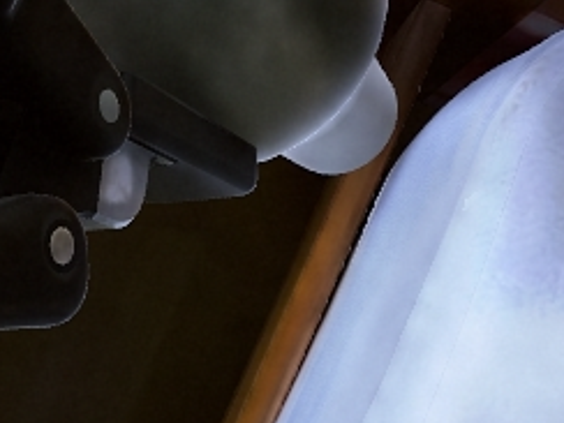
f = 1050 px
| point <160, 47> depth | 0.145 m. |
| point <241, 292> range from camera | 1.140 m. |
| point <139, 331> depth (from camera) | 1.130 m. |
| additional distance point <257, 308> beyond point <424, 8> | 0.511 m. |
